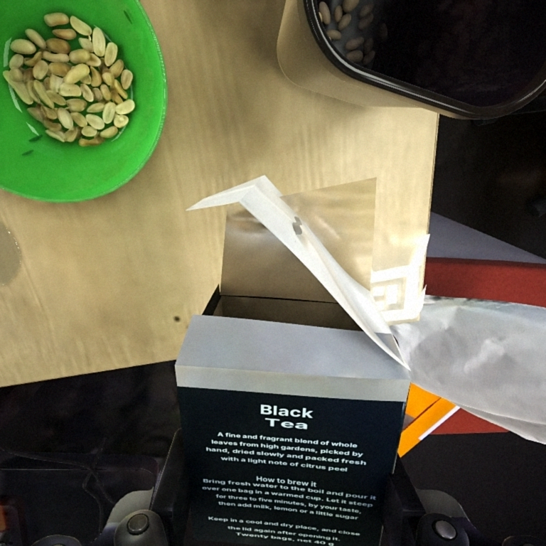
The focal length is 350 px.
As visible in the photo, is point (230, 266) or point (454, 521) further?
point (230, 266)

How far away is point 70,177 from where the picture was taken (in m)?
0.272

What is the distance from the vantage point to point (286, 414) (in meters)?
0.107

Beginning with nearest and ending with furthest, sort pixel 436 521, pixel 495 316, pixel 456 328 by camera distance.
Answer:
pixel 436 521 → pixel 495 316 → pixel 456 328

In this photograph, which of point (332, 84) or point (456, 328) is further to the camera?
point (456, 328)

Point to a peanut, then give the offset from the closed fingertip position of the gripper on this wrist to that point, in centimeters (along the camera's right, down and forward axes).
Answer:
(82, 121), offset (-15.7, -18.8, 13.5)

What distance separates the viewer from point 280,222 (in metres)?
0.103

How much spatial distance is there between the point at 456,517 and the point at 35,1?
368 millimetres

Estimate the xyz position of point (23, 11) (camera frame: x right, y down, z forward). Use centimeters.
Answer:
(-17.6, -18.4, 24.6)

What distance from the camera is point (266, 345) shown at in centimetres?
10.4

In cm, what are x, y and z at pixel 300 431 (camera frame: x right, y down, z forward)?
(0.9, 4.9, 10.9)

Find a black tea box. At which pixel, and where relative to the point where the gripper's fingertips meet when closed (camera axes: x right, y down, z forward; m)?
[276, 367], offset (-0.004, -0.040, -0.040)

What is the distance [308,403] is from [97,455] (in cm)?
39.3

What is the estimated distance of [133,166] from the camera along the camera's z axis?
10.17 inches

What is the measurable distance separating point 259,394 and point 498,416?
1.797ft

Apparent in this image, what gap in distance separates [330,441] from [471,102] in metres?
0.190

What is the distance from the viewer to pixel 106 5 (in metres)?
0.241

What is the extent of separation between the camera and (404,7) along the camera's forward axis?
28.1 cm

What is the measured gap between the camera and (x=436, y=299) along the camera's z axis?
0.480 metres
